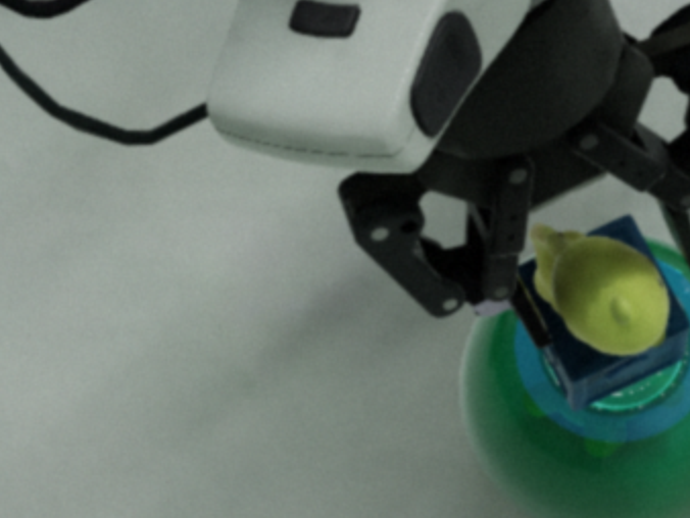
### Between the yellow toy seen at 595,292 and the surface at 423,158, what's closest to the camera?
The surface at 423,158

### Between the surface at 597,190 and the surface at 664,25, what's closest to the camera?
The surface at 664,25

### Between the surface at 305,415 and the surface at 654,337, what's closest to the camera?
The surface at 654,337

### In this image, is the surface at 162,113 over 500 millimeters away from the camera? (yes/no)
Yes

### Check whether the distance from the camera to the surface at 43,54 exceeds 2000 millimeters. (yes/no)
No

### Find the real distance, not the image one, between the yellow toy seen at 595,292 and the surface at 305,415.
257 millimeters

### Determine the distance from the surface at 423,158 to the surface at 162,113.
460 millimeters

